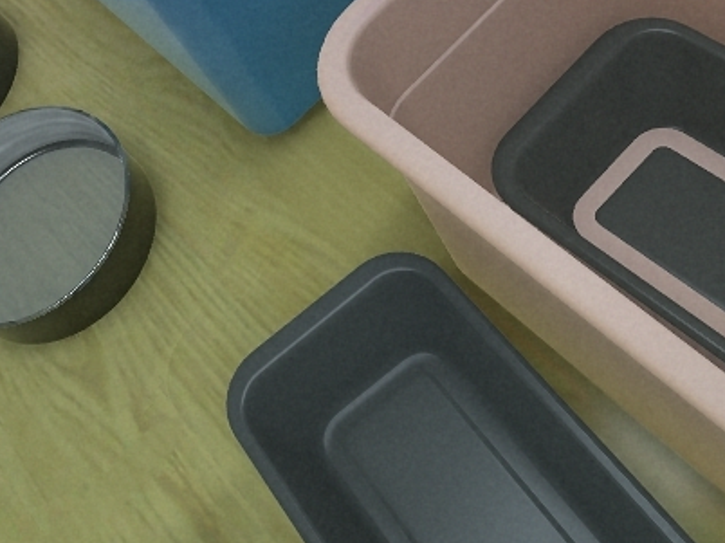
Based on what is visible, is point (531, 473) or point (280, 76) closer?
point (531, 473)

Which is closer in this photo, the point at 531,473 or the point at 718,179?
the point at 531,473

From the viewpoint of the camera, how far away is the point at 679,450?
0.373 metres

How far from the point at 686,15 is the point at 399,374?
23.5cm

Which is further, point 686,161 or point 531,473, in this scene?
point 686,161

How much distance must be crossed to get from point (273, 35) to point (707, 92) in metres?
0.223

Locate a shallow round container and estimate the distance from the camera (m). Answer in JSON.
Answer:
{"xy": [4, 253], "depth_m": 0.515}

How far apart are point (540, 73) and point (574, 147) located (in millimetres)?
43

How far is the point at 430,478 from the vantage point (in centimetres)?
40.6

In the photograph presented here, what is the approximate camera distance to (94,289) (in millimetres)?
460

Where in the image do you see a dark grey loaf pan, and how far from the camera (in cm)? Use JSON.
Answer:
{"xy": [552, 147], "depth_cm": 41.4}

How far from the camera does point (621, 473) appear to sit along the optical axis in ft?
1.124

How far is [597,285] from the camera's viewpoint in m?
0.248

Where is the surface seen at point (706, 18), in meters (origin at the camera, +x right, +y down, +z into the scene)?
(0.171, -0.126, 0.415)

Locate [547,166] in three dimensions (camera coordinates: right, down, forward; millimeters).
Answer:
(93, -53, 418)

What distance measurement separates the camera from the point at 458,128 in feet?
1.272

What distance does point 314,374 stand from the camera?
0.411 meters

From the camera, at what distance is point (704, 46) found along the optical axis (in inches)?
15.81

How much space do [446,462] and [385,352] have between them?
0.207ft
